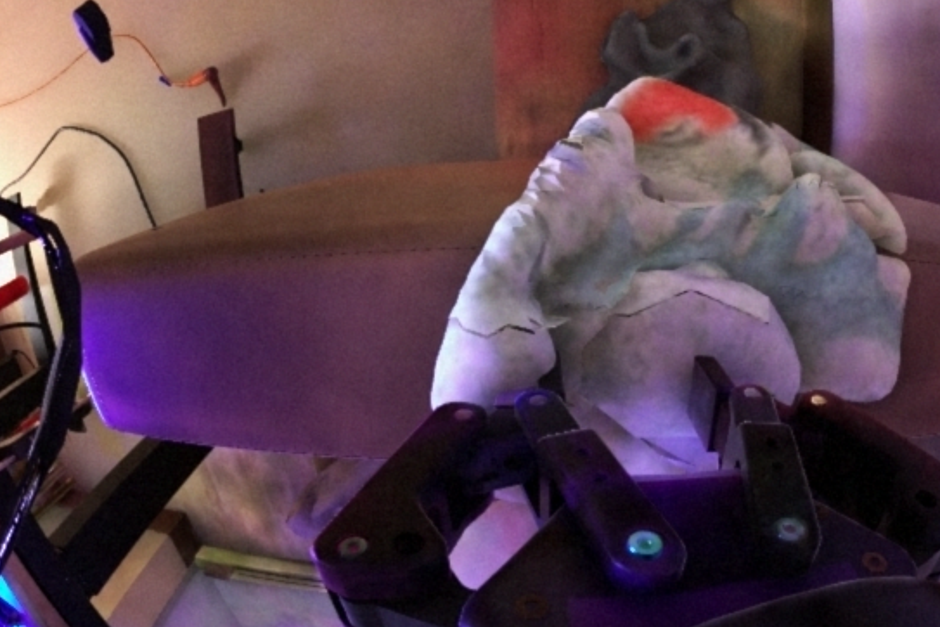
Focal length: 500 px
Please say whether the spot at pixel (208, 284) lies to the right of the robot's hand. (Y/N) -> N
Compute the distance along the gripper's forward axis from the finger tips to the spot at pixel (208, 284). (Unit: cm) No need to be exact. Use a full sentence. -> Projected onto the approach axis, the distance from the fingertips to the spot at pixel (208, 284) comes to 2 centimetres.
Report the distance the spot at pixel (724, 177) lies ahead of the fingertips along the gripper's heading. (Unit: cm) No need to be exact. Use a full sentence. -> The remaining forward travel before the fingers are even with the spot at pixel (724, 177) is 5 centimetres.
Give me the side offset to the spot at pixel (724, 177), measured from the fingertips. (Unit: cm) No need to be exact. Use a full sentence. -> To be in line with the spot at pixel (724, 177), the fingertips should slide 5 centimetres to the right.
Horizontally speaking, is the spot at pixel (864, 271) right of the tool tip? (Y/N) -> Y
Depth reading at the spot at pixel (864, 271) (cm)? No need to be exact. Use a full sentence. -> Looking through the camera, the spot at pixel (864, 271) is about 16 centimetres away.
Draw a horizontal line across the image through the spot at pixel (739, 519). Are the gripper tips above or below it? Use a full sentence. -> In the image, the gripper tips are above the spot at pixel (739, 519).
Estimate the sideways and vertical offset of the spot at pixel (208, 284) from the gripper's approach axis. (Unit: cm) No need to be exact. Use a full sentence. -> Aligning the claw with the spot at pixel (208, 284) in gripper coordinates takes 17 centimetres to the left and 3 centimetres up.
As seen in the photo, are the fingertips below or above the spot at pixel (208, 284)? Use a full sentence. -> In the photo, the fingertips are below the spot at pixel (208, 284).
